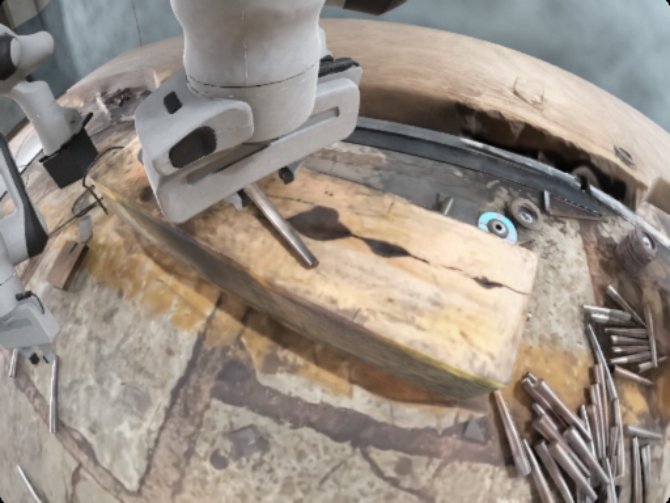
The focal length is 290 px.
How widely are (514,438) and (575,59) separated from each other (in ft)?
5.581

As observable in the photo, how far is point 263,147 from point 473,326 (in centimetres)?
25.5

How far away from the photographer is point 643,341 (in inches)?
12.32

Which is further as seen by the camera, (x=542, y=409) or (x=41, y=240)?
(x=41, y=240)

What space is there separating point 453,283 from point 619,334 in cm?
44.5

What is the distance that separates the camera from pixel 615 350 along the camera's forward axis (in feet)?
1.030

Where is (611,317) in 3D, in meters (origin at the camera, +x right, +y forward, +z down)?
(0.526, 0.352, 0.126)

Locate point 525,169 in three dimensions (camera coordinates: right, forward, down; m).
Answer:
(0.473, 0.583, -0.203)

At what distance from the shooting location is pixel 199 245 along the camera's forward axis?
0.326 meters

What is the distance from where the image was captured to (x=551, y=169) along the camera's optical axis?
0.558m

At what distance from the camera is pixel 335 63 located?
19.7cm

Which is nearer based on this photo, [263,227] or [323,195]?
[263,227]

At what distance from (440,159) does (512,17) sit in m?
1.149

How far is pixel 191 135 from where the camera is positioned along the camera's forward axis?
0.456 ft

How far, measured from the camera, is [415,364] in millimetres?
282

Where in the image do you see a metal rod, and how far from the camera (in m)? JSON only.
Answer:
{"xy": [261, 199], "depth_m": 0.331}

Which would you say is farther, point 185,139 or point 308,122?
point 308,122

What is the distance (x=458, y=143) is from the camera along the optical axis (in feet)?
2.007
